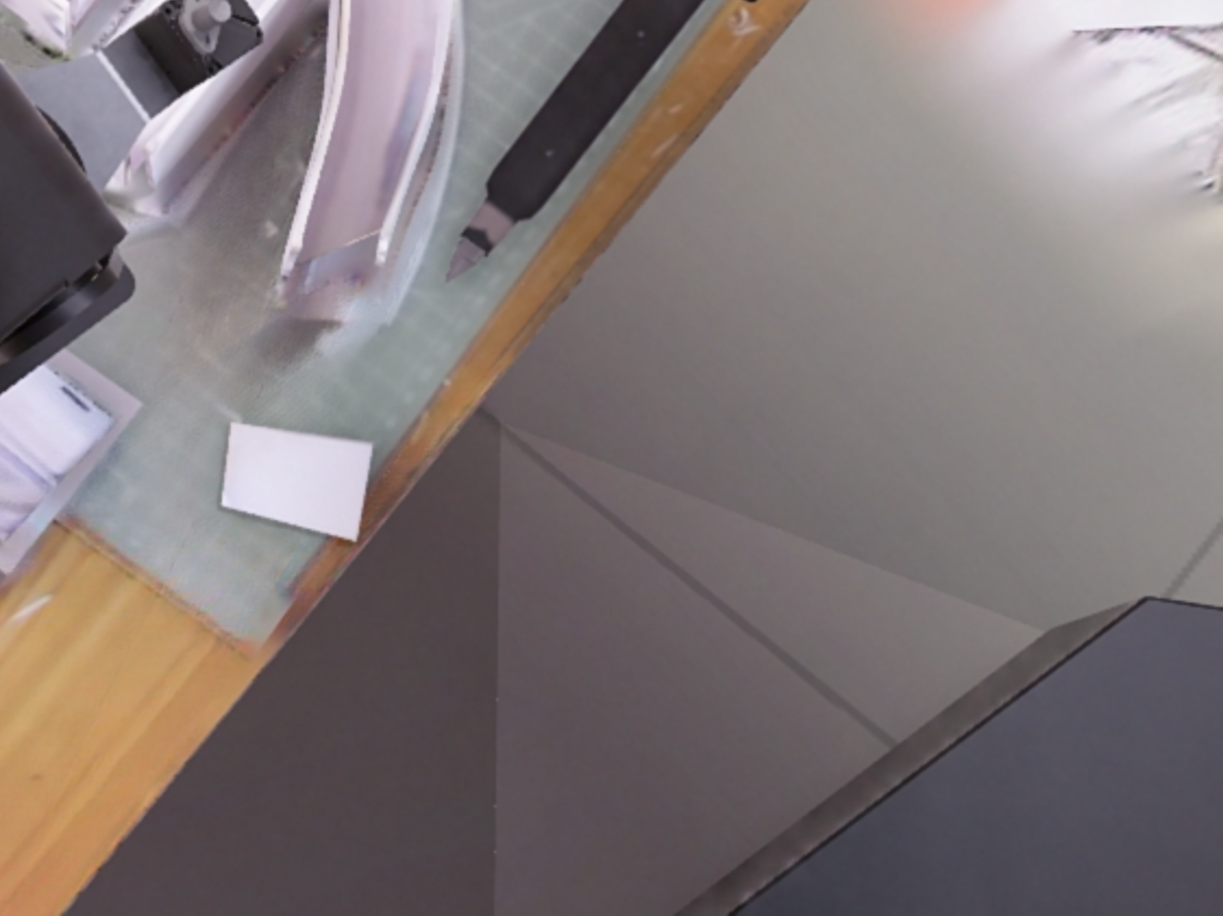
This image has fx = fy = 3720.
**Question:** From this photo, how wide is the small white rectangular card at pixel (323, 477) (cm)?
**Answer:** 3 cm

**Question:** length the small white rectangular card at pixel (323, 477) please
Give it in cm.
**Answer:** 5 cm

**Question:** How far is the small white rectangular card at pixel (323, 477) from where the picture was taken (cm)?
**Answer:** 125 cm

